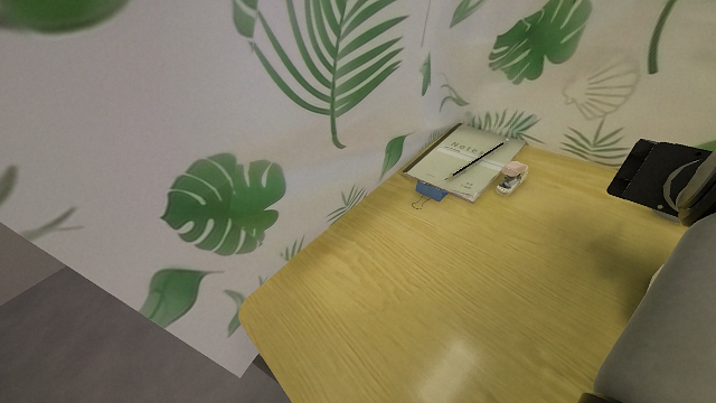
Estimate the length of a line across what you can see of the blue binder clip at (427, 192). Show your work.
True size ≈ 5.2 cm
Endpoints: (416, 187), (442, 199)
Size in pixels = √((442 − 416)² + (199 − 187)²) = 29 px
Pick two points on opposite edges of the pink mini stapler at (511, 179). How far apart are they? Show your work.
True size ≈ 6.0 cm
Endpoints: (506, 195), (517, 161)
Size in pixels = √((517 − 506)² + (195 − 161)²) = 36 px
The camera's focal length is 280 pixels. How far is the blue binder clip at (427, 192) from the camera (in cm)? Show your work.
Distance = focal length × true size ÷ size in pixels = 280 × 5.2 ÷ 29 = 50.2 cm
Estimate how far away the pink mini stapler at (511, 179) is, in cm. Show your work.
Distance = focal length × true size ÷ size in pixels = 280 × 6.0 ÷ 36 = 46.7 cm
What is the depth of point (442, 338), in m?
0.327
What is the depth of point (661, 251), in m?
0.363
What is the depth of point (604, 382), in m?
0.127
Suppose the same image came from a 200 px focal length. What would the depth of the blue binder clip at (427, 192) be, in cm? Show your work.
Distance = focal length × true size ÷ size in pixels = 200 × 5.2 ÷ 29 = 35.9 cm
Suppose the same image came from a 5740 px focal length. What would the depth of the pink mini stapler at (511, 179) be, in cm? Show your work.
Distance = focal length × true size ÷ size in pixels = 5740 × 6.0 ÷ 36 = 956.7 cm
